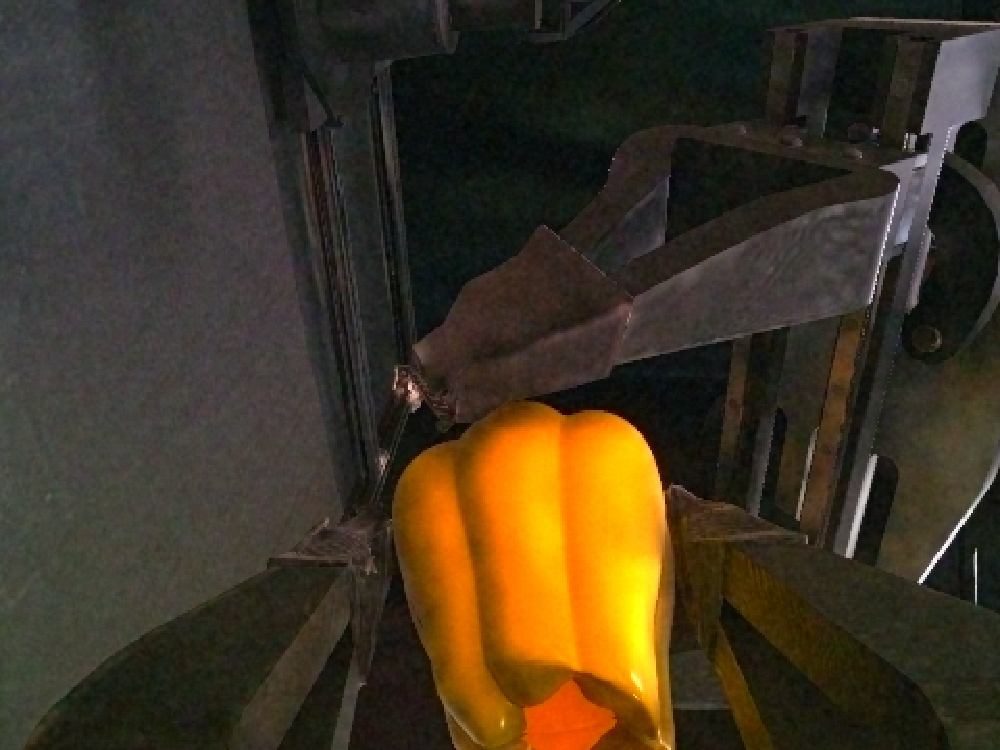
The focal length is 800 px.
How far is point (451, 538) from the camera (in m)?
0.122
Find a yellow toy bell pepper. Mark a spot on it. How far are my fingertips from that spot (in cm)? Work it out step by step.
Where the fingertips would meet: at (523, 513), depth ≈ 15.1 cm
Yellow toy bell pepper: at (559, 542), depth ≈ 11.6 cm
Forward = object depth - fingertip depth = 11.6 - 15.1 = -3.5 cm
Right of the fingertips ≈ 0.2 cm
Down from the fingertips ≈ -0.2 cm
Distance = √(forward² + right² + down²) = √((-3.5)² + 0.2² + (-0.2)²) = 3.5 cm
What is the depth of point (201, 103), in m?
0.412
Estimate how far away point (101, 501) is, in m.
0.342
